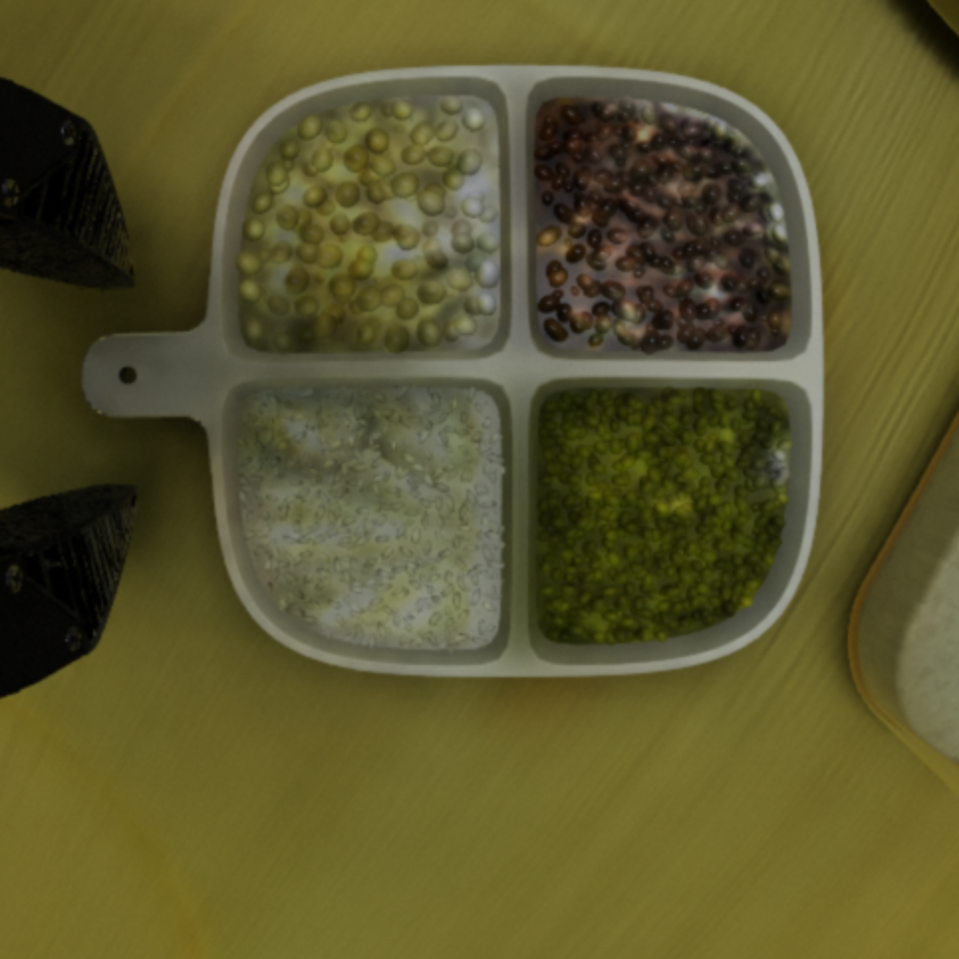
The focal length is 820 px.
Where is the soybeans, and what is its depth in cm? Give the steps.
Location: (404, 306)
Endpoints: (355, 305), (500, 300)
Size in the image = √((500 − 355)² + (305 − 300)²) = 145 px
Physical size ≈ 3.8 cm
Depth = focal length × physical size ÷ size in the image = 820 × 3.8 ÷ 145 = 21.5 cm
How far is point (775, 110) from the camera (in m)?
0.218
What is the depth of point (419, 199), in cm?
20.9
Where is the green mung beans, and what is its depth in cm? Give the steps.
Location: (582, 616)
Endpoints: (536, 595), (659, 595)
Size in the image = 659 − 536 = 123 px
Physical size ≈ 3.4 cm
Depth = focal length × physical size ÷ size in the image = 820 × 3.4 ÷ 123 = 22.7 cm
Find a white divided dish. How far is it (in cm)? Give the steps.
Location: (173, 368)
Endpoints: (452, 66), (452, 677)
Size in the image = 677 − 66 = 611 px
Physical size ≈ 16.5 cm
Depth = focal length × physical size ÷ size in the image = 820 × 16.5 ÷ 611 = 22.1 cm
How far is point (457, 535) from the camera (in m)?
0.215
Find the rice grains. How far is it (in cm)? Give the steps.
Location: (284, 417)
Endpoints: (238, 435), (366, 435)
Size in the image = 366 − 238 = 128 px
Physical size ≈ 3.5 cm
Depth = focal length × physical size ÷ size in the image = 820 × 3.5 ÷ 128 = 22.4 cm
